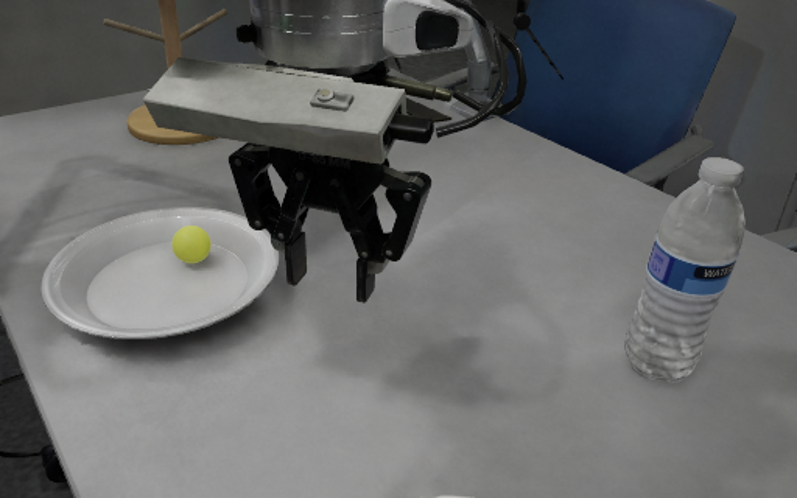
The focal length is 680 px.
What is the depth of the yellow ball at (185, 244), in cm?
68.0
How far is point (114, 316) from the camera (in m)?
0.645
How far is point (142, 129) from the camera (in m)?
0.986
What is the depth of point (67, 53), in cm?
157.5
